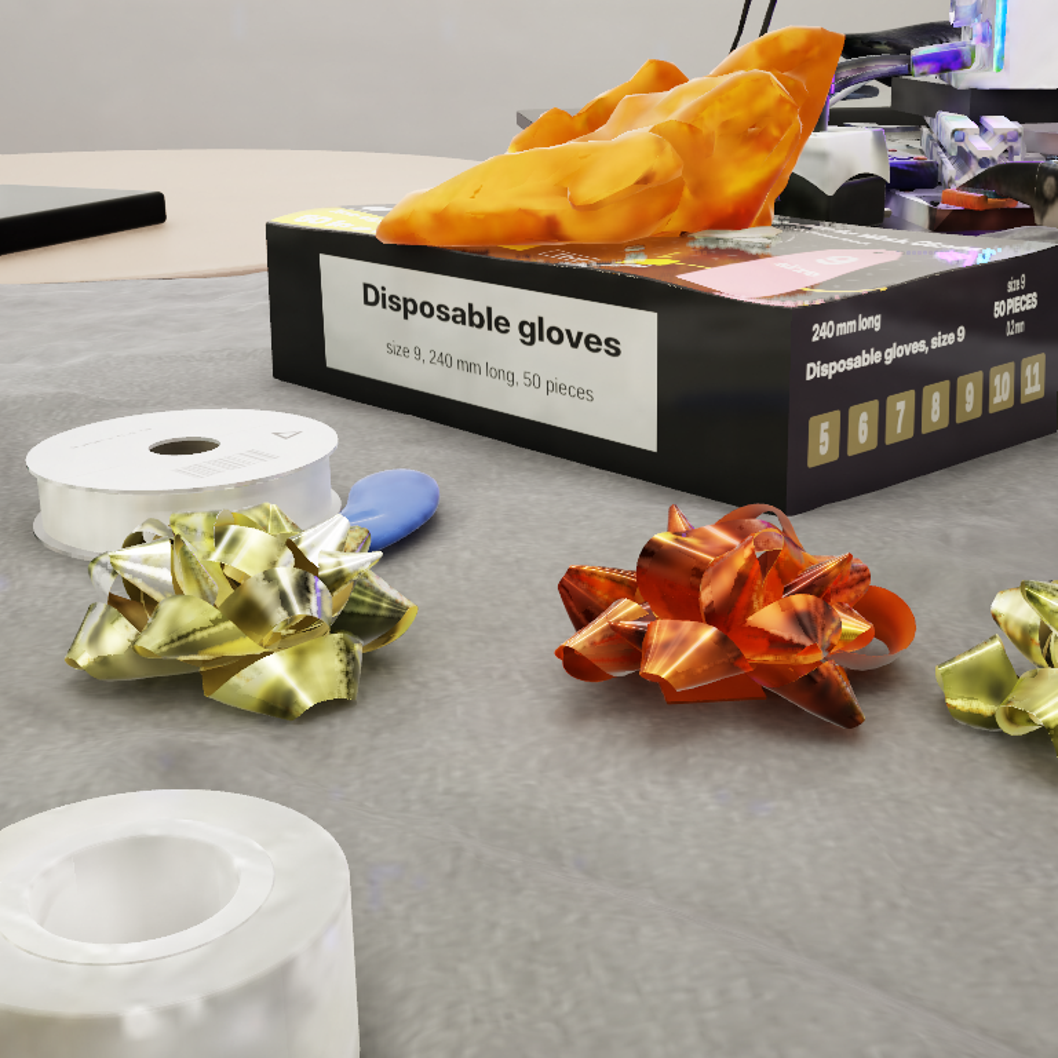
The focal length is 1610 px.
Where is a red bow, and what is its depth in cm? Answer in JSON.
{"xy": [690, 601], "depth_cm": 31.6}
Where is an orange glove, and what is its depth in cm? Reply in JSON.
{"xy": [645, 131], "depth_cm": 50.2}
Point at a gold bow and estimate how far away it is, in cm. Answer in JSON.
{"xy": [212, 615], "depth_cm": 31.3}
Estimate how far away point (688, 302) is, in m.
0.437
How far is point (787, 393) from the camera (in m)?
0.419
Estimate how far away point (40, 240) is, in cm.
107.5
